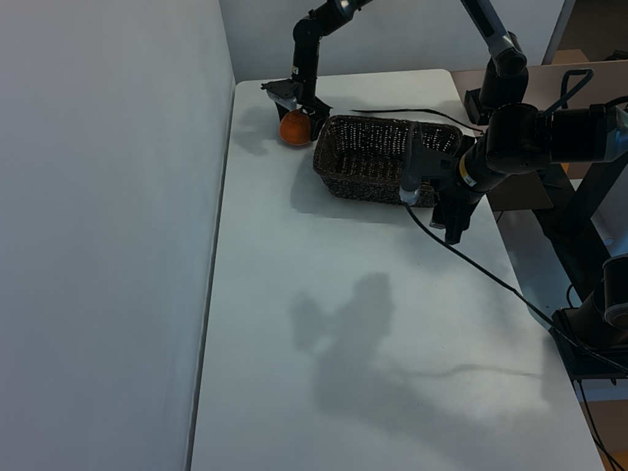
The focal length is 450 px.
What's farther from the viewpoint: the dark brown woven basket at (376,188) or the spot at pixel (541,436)?
The dark brown woven basket at (376,188)
If I'm looking through this camera, how far away is the spot at pixel (254,252)?
36.2 inches
With the spot at pixel (116,205) as zero, what's the depth of the spot at pixel (252,204)?
19.4 inches
Out of the spot at pixel (249,203) and the spot at pixel (80,168), which is closer in?
The spot at pixel (80,168)
Guess how far the spot at pixel (305,45) is from the lens.
38.1 inches
How far is the dark brown woven basket at (376,188) to the spot at pixel (252,204)?
10.8 inches
How much is the distance from the spot at pixel (80,168) to the spot at pixel (305,45)?
26.1 inches
